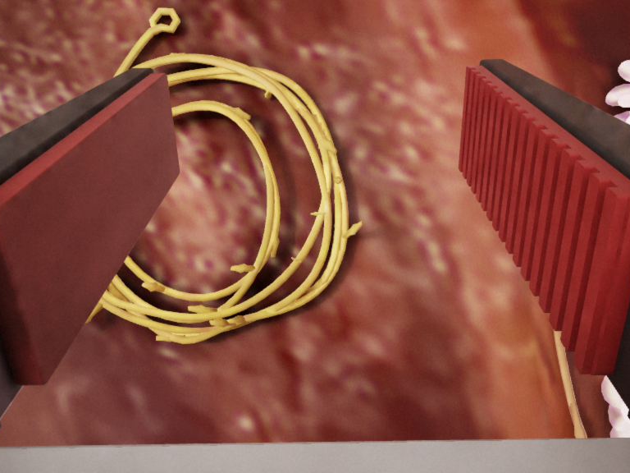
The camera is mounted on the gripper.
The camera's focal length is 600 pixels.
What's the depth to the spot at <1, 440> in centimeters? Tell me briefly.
Depth: 25.2 centimetres.

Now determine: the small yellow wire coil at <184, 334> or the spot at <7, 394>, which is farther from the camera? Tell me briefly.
The small yellow wire coil at <184, 334>, by depth.

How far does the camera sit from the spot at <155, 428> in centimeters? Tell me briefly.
Maybe 25.4 centimetres.

